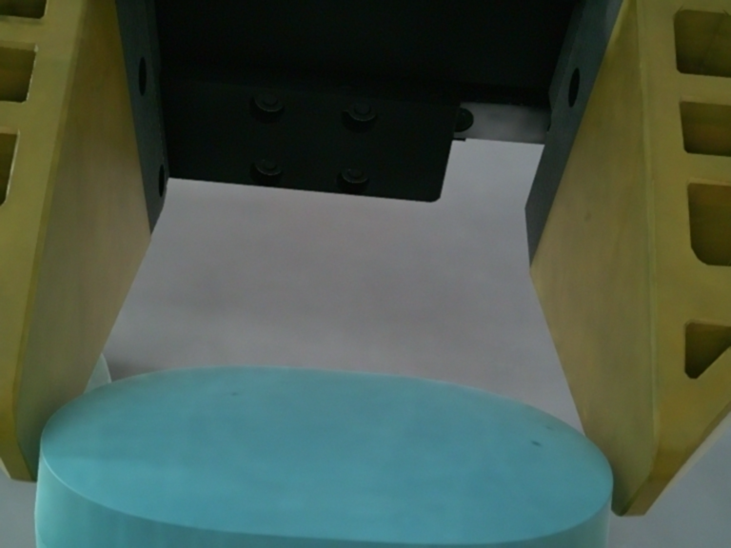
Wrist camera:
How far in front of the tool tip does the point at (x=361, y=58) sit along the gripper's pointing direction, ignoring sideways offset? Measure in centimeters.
7.6 centimeters
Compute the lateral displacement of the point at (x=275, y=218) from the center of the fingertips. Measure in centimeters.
left by 3.1 centimeters
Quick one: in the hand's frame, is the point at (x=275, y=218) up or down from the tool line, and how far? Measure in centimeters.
down by 6.4 centimeters
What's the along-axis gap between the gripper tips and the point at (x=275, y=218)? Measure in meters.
0.245 meters
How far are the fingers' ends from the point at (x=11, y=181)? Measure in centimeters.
5.3 centimeters
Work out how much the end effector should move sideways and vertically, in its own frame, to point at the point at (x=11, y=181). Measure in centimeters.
left by 3.2 centimeters, up by 4.0 centimeters
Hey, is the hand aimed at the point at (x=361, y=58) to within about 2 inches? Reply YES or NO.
YES
